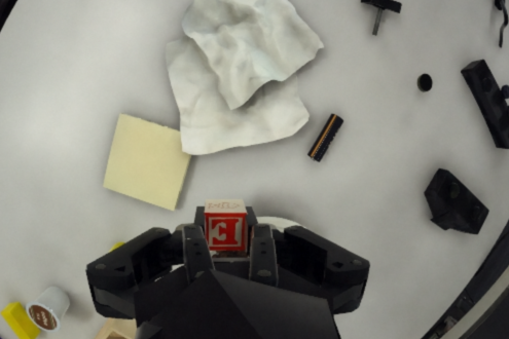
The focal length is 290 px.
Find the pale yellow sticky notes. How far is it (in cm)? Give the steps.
Pixel: (149, 165)
Endpoints: (111, 150), (186, 173)
Size in pixels = √((186 - 111)² + (173 - 150)²) = 78 px
Actual size ≈ 7.7 cm
Distance from the camera = focal length · actual size / size in pixels = 290 · 7.7 / 78 = 28.6 cm
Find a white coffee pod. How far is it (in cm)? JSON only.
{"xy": [56, 306], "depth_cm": 28.1}
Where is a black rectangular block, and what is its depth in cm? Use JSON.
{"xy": [504, 135], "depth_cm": 23.6}
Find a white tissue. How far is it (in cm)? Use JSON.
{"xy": [259, 113], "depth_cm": 25.8}
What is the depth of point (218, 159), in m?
0.279
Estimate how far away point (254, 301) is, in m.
0.068
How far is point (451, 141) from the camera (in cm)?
26.7
